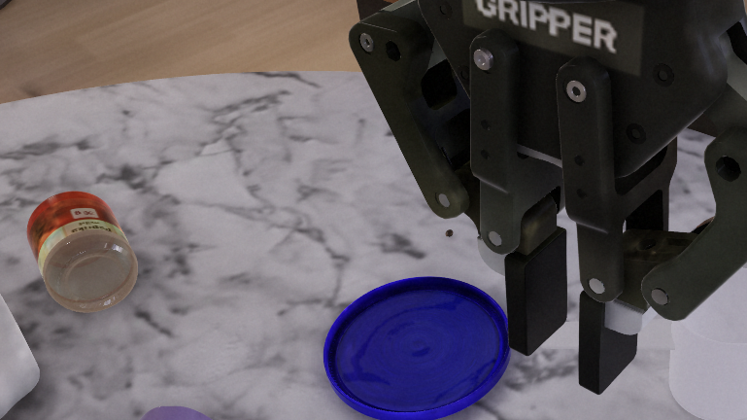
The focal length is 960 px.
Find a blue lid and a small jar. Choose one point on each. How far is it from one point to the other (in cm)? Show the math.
Blue lid: pixel (415, 338), depth ~ 45.2 cm
Small jar: pixel (104, 263), depth ~ 47.6 cm
Difference across the image ~ 15.9 cm
Depth difference = 47.6 - 45.2 = 2.4 cm
Straight-line distance = sqrt(difference across the image**2 + depth difference**2) = sqrt(15.9**2 + 2.4**2) = 16.1 cm
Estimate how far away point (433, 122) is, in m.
0.267
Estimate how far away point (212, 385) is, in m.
0.447
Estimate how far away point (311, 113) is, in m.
0.613
